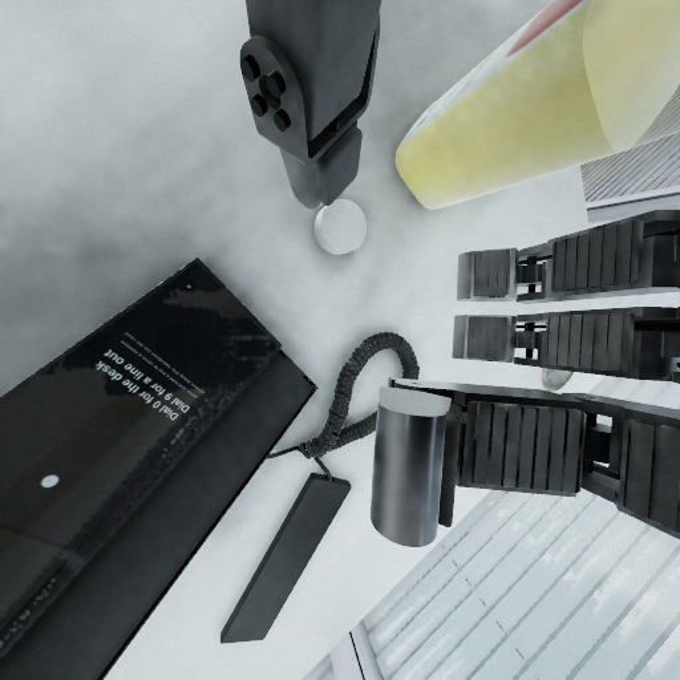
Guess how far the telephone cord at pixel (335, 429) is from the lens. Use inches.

Maybe 8.4 inches.

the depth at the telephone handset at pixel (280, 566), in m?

That's 0.247 metres.

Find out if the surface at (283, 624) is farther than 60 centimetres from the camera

no

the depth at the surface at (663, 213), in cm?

The depth is 8.1 centimetres.

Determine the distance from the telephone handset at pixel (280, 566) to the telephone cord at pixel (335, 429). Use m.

The distance is about 0.157 metres.

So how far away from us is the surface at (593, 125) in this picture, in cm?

10.1 centimetres.

